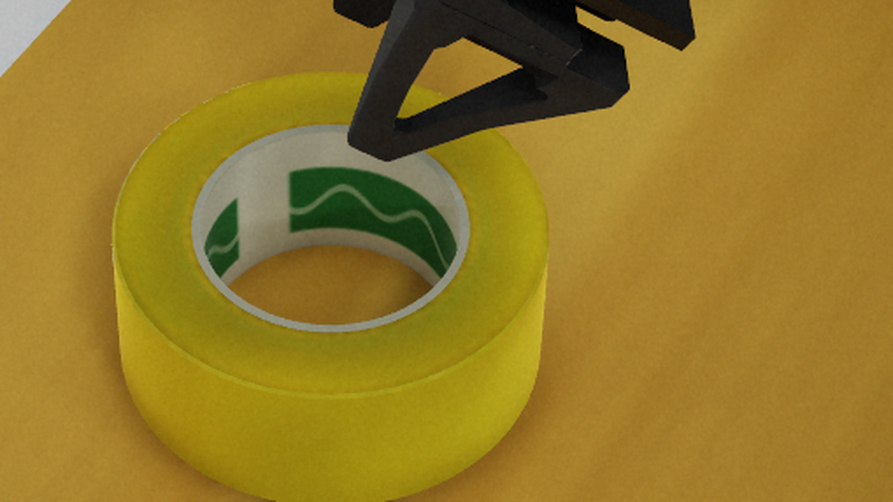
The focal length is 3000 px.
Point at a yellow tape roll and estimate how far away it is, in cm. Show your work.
Position in the image: (371, 429)
Endpoints: (116, 286), (545, 286)
Apparent size = 545 - 116 = 429 px
True size ~ 12.5 cm
Distance = focal length * true size / apparent size = 3000 * 12.5 / 429 = 87.4 cm
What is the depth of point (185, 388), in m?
0.867
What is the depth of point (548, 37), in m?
0.779
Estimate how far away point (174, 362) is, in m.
0.862
